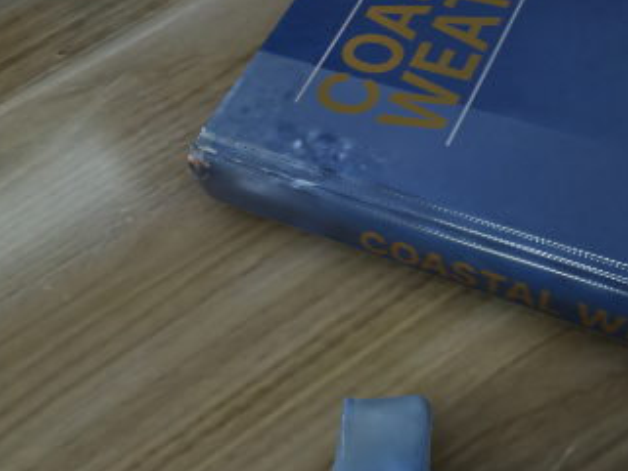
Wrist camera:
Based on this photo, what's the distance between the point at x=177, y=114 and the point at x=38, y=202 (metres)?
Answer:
0.056
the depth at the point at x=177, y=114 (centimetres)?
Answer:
28.2
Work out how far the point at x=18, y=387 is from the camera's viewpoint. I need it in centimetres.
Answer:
23.3
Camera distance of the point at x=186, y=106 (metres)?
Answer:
0.283
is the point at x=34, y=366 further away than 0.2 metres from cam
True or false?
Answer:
True.
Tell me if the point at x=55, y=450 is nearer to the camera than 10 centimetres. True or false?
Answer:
False.
